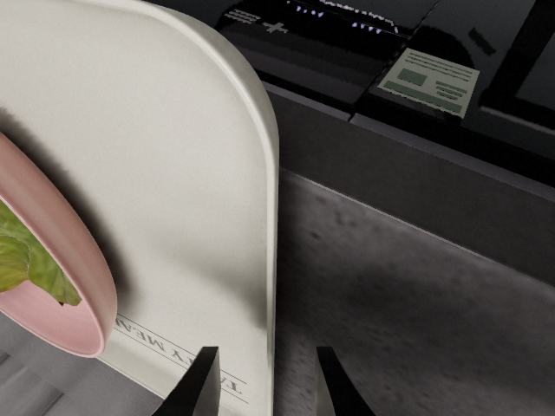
If you measured straight from the point at (141, 321) to the point at (249, 38) with a ruler, what would you get? Answer: 189 mm
Could you check which is nearer to the camera, the point at (434, 109) or the point at (141, 321)? Answer: the point at (434, 109)
How far from the camera would you say the point at (148, 395) is? Answer: 384 mm
Straight-line distance, the point at (410, 68) to the point at (295, 408)? Answer: 206 mm
Length of the straight line joining the point at (434, 109) and the point at (307, 59)? Answer: 79 mm
